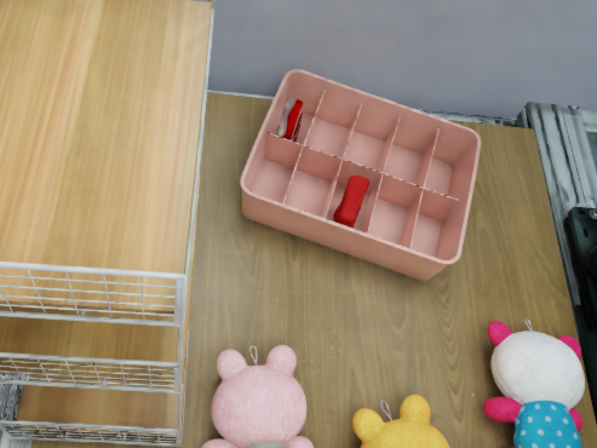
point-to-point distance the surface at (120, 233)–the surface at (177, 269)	1.9 in
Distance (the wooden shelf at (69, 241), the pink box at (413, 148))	28.2 in
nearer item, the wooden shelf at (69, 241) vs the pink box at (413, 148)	the wooden shelf
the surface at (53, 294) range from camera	17.0 in
